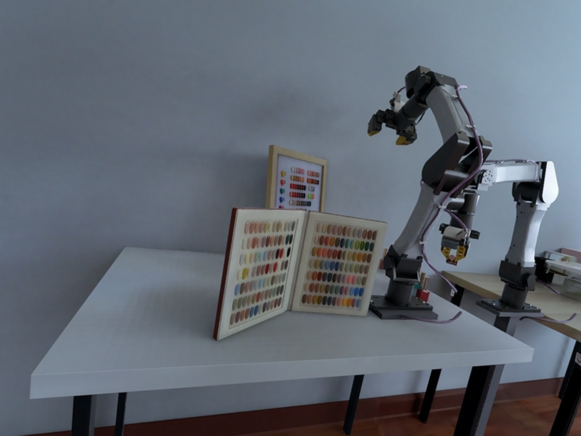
distance camera the nail sample book at (265, 279)
Tell me briefly.

58.5 cm from the camera.

From the camera, how far is the spot at pixel (231, 237)? Tell me briefly.

Maybe 48.9 cm.

Estimate depth: the spot at pixel (400, 107). Tell me briefly.

About 91.9 cm.

Which one is closer up, the spot at pixel (278, 150) or the spot at pixel (310, 278)? Tell me briefly.

Closer: the spot at pixel (310, 278)

Compute the depth of the spot at pixel (356, 243) in camera coordinates. Answer in a sentence.

Its depth is about 68.2 cm.

